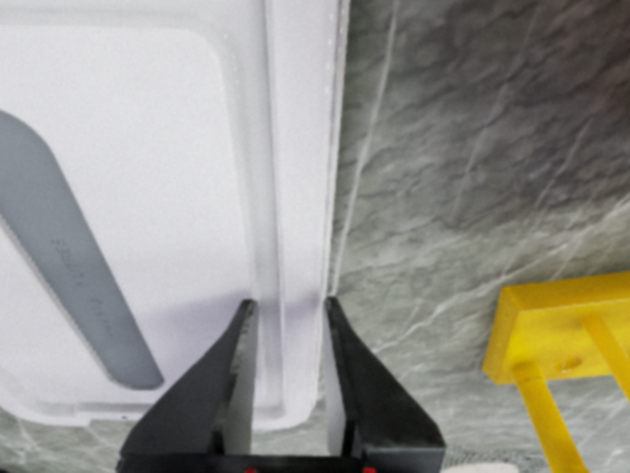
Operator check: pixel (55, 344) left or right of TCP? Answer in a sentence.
To line up with pixel (55, 344), the gripper must shift left.
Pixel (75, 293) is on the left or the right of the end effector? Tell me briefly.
Pixel (75, 293) is positioned to the gripper's left.
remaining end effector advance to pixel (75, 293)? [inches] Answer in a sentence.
The approach-axis offset between the TCP and pixel (75, 293) is 0.5 in.
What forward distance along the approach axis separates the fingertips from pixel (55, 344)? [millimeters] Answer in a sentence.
The forward distance from the fingertips along the tool axis to pixel (55, 344) is 23 mm.
